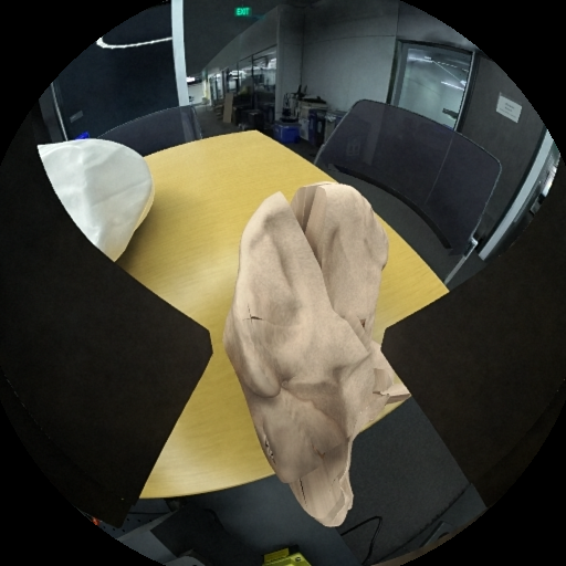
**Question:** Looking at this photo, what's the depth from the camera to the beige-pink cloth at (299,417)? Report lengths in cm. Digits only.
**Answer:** 7.0

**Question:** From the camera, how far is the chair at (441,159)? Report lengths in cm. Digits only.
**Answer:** 36.9

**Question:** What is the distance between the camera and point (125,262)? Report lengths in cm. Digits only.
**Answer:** 25.1

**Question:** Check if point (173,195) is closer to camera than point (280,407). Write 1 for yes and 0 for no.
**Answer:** 0

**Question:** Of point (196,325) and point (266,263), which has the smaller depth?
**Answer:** point (196,325)

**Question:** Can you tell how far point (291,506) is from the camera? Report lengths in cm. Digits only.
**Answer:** 17.8

